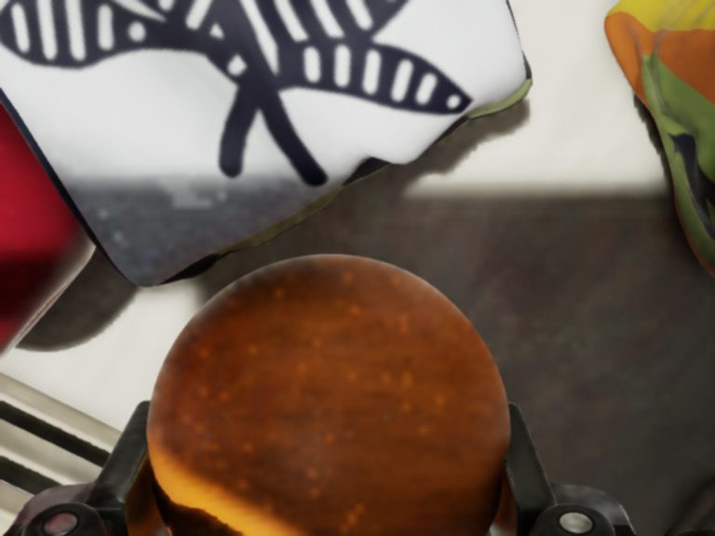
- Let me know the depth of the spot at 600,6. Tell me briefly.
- Its depth is about 19.0 cm.
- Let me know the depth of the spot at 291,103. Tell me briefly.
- Its depth is about 12.0 cm.
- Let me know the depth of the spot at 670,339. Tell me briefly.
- Its depth is about 21.8 cm.
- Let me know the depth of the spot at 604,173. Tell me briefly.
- Its depth is about 20.3 cm.
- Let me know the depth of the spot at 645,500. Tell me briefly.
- Its depth is about 23.5 cm.
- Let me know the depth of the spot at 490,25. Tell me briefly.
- Its depth is about 12.0 cm.
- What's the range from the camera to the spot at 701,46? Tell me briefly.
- Maybe 13.2 cm.
